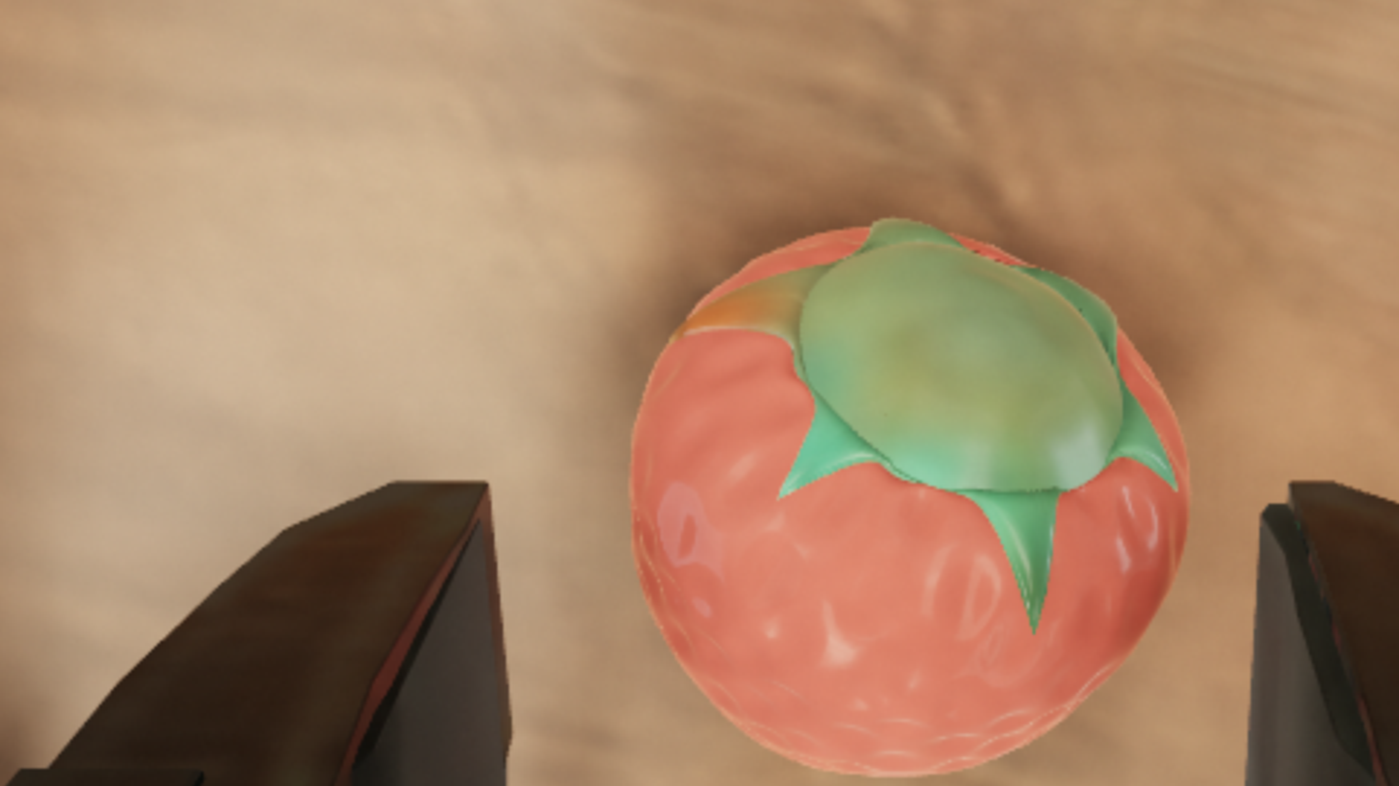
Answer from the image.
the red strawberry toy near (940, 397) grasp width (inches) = 1.5
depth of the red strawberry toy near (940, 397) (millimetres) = 122
